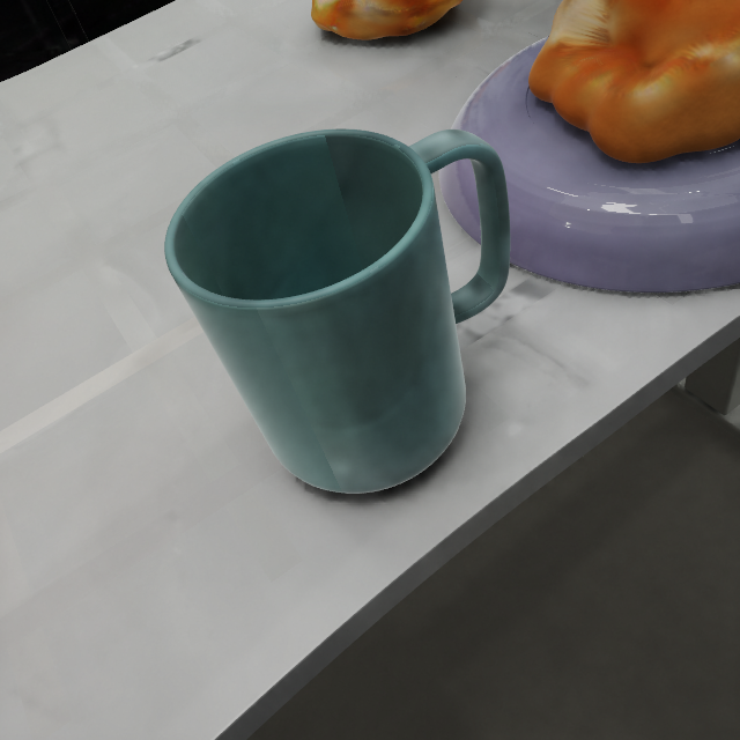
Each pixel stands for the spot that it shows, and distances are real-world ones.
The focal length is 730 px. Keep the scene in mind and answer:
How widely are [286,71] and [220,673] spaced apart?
0.378 m

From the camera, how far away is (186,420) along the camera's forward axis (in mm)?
295

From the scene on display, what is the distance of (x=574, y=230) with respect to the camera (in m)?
0.290

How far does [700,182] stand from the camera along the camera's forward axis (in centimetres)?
27.7

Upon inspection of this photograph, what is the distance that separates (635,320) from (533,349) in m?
0.040

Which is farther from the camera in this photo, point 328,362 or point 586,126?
point 586,126

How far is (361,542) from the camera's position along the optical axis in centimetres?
24.3

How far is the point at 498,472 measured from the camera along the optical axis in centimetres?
25.0

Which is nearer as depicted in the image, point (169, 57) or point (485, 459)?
point (485, 459)

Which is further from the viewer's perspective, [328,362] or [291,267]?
[291,267]

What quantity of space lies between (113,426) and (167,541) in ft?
0.215

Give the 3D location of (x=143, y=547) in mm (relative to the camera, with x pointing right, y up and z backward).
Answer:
(-80, -63, -260)

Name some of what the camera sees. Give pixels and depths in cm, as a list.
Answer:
- teal mug [324, 251]: 25.8 cm

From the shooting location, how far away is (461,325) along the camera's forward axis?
29.7 cm

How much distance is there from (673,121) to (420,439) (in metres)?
0.155

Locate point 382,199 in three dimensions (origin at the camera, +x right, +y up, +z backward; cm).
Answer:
(0.4, 5.5, -23.5)

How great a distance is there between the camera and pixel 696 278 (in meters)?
0.279

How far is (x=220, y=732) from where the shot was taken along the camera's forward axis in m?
0.214
